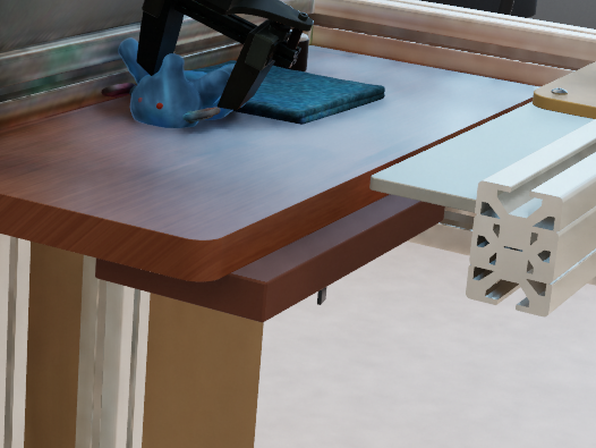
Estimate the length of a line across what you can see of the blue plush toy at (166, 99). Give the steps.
Real span ≈ 4.1 cm
Edge pixels: (160, 126), (178, 54)
Apparent span = sqrt((178 - 160)^2 + (126 - 54)^2) = 74 px
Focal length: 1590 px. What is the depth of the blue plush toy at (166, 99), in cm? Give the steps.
Distance from the camera = focal length * real span / apparent span = 1590 * 4.1 / 74 = 88.1 cm
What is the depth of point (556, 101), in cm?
85.1
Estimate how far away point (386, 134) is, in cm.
89.3
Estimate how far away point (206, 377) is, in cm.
147.2
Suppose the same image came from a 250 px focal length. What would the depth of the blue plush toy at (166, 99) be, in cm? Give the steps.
Distance from the camera = focal length * real span / apparent span = 250 * 4.1 / 74 = 13.9 cm
